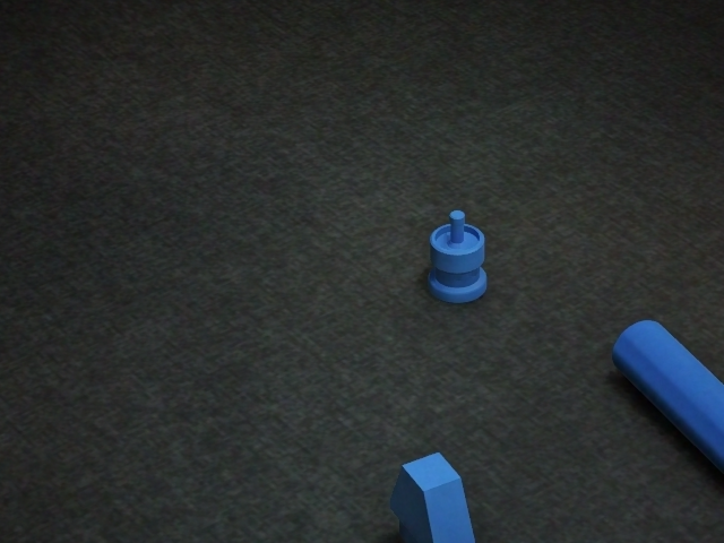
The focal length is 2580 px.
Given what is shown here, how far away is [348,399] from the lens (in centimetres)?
61.3

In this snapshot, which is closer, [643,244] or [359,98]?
[643,244]

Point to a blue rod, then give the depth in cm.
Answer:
(656,354), 60.0 cm

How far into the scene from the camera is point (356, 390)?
616 millimetres

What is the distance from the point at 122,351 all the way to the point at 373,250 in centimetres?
7.3

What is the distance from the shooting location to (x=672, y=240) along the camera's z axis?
662 millimetres

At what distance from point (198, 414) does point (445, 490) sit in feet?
0.278

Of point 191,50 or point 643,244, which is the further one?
point 191,50

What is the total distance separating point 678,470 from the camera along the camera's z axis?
58.9cm

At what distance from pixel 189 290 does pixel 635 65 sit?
6.26 inches

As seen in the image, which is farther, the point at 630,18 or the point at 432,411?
the point at 630,18

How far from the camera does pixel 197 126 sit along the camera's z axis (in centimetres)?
71.2

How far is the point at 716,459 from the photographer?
1.901 ft

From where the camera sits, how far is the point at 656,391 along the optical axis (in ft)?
1.956

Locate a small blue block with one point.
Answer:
[424,507]

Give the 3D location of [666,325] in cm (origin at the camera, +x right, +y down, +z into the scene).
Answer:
(7.5, 1.3, 63.3)

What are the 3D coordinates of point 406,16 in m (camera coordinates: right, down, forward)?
(0.013, -0.075, 0.757)

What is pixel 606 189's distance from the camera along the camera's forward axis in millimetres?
682

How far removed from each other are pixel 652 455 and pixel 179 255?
0.141 metres

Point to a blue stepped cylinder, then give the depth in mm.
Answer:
(467, 284), 641 mm
